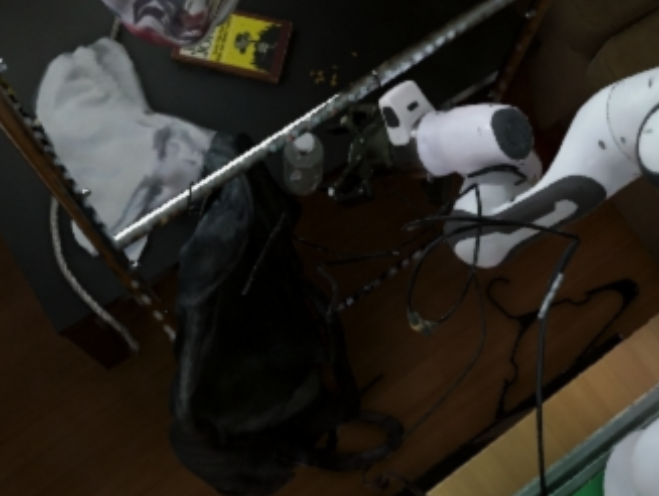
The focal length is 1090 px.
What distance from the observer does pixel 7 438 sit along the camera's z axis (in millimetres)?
2117

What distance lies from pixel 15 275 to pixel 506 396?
999 millimetres

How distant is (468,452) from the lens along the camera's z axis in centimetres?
204.4

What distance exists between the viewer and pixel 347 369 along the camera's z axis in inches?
80.82

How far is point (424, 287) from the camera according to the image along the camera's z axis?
2.20m

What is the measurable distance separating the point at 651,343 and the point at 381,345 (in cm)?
79.4

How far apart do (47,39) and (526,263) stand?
103.6 centimetres

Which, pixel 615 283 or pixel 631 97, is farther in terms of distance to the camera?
pixel 615 283

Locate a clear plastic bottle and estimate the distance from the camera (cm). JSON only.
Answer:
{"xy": [297, 170], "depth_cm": 162.5}

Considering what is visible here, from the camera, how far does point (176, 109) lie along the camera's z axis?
1794mm

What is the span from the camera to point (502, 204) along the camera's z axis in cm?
137.3

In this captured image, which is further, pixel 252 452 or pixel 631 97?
pixel 252 452

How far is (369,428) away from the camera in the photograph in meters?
2.14

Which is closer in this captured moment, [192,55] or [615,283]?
[192,55]

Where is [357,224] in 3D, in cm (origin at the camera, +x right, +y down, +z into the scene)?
(5.8, -4.8, 222.7)

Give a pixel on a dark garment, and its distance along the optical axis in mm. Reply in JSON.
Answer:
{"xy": [210, 287], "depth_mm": 1410}

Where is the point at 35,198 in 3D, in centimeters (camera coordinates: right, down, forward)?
(-47.2, -8.0, 175.4)

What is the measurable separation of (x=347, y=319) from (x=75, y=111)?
73.7cm

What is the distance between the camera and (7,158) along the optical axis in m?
1.77
